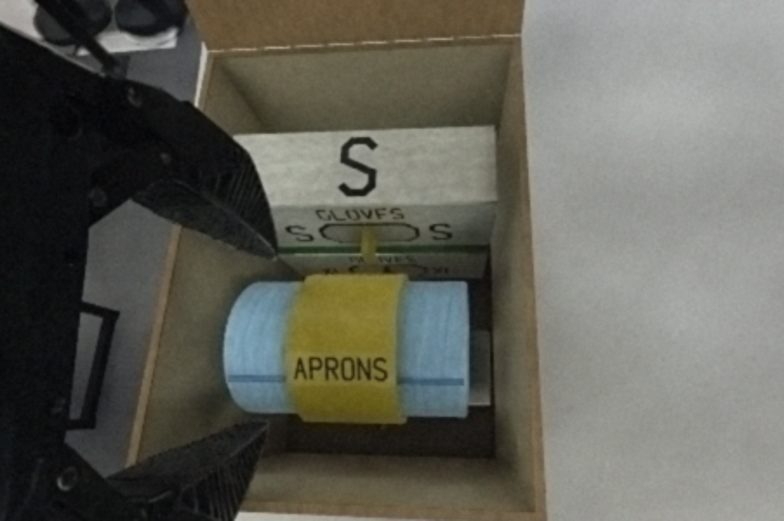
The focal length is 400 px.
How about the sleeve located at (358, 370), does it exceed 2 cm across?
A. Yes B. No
A

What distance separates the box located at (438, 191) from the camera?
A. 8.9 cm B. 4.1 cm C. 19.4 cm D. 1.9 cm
C

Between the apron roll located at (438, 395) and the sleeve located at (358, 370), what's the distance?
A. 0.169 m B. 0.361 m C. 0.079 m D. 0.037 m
D

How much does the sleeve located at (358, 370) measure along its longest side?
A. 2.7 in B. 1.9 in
A

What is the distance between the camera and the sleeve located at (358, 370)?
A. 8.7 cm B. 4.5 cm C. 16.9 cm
C

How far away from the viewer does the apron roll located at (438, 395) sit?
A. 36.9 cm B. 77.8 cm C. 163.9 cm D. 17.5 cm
D

